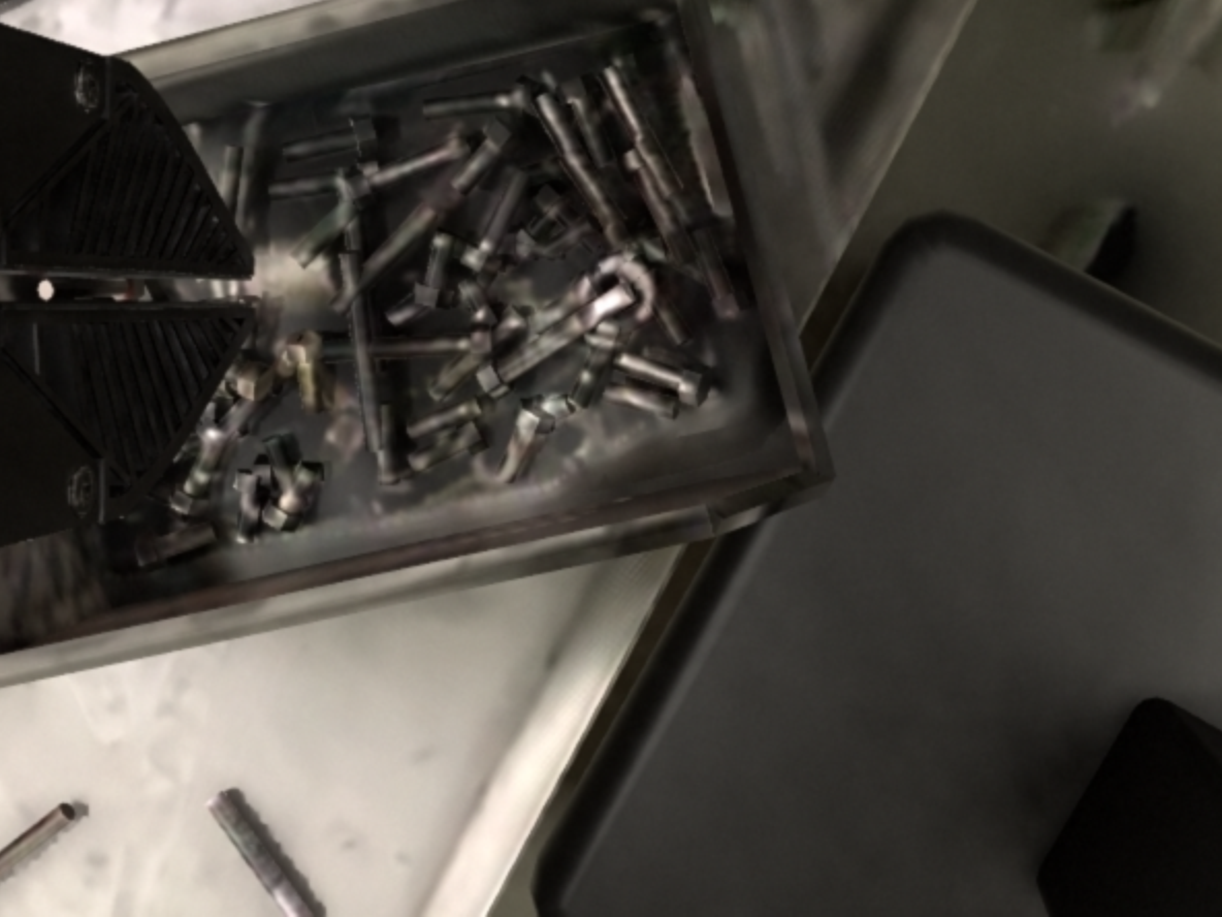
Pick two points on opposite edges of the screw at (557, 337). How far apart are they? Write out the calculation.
True size ~ 3.4 cm
Edge pixels: (483, 387), (630, 289)
Apparent size = sqrt((630 - 483)**2 + (387 - 289)**2) = 177 px
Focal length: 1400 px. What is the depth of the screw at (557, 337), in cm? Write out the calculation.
Distance = focal length * true size / apparent size = 1400 * 3.4 / 177 = 26.9 cm
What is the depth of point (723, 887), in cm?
92.5
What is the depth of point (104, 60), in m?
0.158
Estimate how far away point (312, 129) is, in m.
0.267
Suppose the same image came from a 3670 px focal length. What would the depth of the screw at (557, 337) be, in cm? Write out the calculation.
Distance = focal length * true size / apparent size = 3670 * 3.4 / 177 = 70.5 cm
